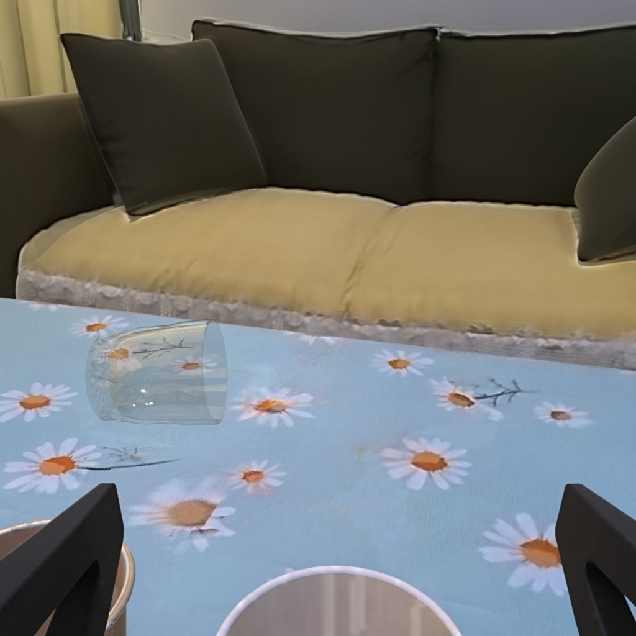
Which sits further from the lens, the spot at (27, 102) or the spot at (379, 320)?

The spot at (27, 102).

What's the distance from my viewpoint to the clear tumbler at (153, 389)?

46.2 centimeters.

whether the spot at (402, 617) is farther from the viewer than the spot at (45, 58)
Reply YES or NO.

NO.

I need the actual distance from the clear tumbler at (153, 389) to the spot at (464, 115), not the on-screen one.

106.8 centimeters.

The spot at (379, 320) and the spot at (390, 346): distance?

31.1 centimeters.

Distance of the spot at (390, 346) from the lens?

63.9 centimeters.

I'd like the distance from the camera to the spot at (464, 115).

133.5 centimeters.

